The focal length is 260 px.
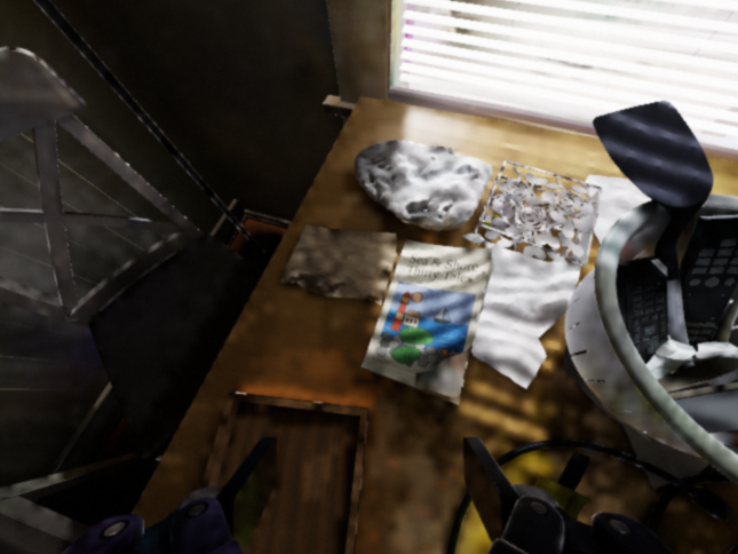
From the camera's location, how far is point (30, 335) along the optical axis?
731mm

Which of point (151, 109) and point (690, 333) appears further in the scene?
point (151, 109)

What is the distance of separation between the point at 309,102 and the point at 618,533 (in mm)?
836

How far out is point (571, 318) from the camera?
11.45 inches

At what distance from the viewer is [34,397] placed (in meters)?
0.781

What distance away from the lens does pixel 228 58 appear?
0.648 metres

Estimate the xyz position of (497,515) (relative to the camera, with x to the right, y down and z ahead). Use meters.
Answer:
(0.043, 0.079, 0.088)

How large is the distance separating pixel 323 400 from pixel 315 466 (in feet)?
0.224

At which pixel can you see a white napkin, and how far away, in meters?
[510, 290], 0.373 meters

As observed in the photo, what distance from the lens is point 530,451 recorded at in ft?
0.979

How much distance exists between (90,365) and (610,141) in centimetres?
138.9

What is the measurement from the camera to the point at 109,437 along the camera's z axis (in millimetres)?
998

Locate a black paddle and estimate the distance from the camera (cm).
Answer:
(680, 168), 24.3 cm

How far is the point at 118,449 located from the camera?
3.270 feet

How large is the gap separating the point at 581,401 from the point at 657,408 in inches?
6.51

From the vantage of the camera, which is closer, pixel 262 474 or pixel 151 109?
pixel 262 474

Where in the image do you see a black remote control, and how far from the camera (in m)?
(704, 305), 0.271 m

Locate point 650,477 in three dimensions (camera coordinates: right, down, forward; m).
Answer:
(0.312, 0.221, 0.288)

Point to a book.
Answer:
(414, 335)

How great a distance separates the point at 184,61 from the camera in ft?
2.279

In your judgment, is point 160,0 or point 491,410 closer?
point 491,410

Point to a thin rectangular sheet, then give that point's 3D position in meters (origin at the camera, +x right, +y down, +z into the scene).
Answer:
(357,268), at (-0.016, -0.014, 0.406)
